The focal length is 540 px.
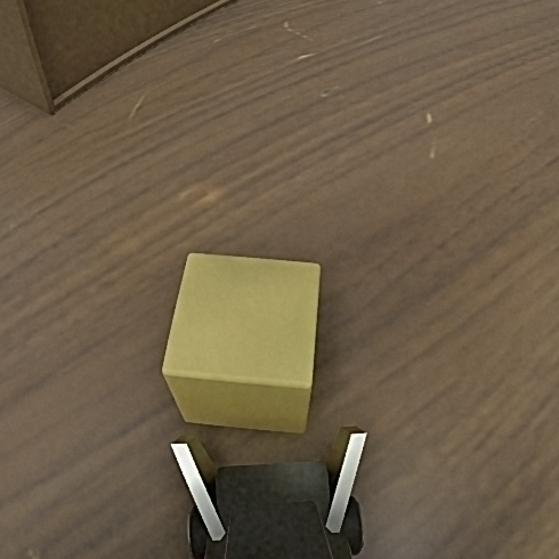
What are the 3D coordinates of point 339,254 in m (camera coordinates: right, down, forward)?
(0.015, -0.006, 0.135)

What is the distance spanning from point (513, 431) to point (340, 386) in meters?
0.041

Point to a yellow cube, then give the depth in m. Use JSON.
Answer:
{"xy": [258, 371], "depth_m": 0.088}

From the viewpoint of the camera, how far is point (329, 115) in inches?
6.58

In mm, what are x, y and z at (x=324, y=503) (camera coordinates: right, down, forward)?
(7, 39, 87)

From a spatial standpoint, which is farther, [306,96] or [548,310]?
[306,96]

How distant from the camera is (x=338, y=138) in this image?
16.1 cm

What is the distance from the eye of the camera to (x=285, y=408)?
0.096 m

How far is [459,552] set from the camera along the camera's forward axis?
9.3cm

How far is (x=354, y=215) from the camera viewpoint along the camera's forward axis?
143mm

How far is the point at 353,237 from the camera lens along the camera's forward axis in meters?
0.138

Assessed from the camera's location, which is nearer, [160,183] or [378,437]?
[378,437]

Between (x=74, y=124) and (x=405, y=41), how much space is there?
130 millimetres

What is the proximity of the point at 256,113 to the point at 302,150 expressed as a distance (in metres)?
0.023

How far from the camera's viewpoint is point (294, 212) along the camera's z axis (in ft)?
0.469

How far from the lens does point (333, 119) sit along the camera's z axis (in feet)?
0.545

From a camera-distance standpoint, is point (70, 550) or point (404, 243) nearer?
point (70, 550)

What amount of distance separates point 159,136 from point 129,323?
66 mm
